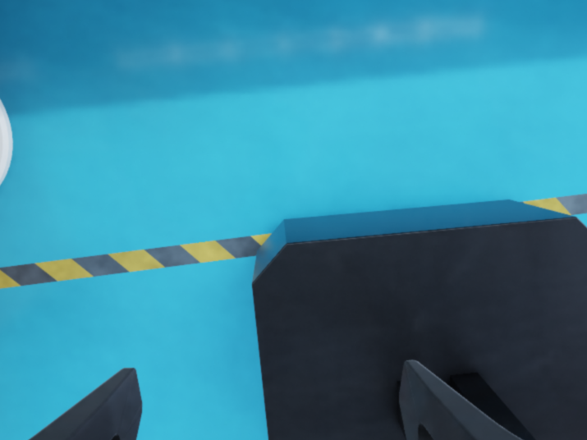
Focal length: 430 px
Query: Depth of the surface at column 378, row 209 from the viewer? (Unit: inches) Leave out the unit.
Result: 36.3
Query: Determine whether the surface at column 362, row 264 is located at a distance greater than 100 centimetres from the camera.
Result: No
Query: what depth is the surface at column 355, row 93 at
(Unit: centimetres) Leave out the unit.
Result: 87.5
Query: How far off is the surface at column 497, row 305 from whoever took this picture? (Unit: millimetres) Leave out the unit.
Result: 714
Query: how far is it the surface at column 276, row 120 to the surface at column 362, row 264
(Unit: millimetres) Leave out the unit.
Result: 367
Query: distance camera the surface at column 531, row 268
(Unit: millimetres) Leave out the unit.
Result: 704
